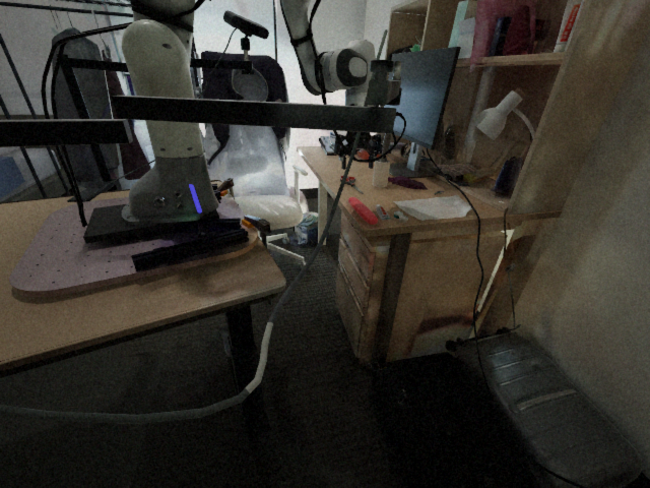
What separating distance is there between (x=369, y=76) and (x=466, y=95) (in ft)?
3.007

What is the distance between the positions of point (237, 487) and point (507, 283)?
1.264 metres

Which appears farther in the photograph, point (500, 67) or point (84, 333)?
point (500, 67)

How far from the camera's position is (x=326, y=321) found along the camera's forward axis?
1.589 metres

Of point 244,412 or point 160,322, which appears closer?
point 160,322

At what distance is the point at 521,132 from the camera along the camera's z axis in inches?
46.42

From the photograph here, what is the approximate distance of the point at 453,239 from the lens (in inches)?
42.31

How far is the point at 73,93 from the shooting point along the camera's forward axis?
88.1 centimetres

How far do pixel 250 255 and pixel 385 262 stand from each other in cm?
56.5

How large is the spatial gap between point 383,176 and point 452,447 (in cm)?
96.5

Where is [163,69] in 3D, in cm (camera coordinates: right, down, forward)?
(-29.0, -31.2, 51.3)

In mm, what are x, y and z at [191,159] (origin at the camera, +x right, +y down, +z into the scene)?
(-310, -197, 664)

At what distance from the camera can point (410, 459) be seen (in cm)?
86.4

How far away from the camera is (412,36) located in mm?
1716

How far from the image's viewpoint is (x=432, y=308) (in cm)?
124.4

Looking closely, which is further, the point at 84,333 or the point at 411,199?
the point at 411,199

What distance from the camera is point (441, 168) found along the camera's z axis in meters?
1.358
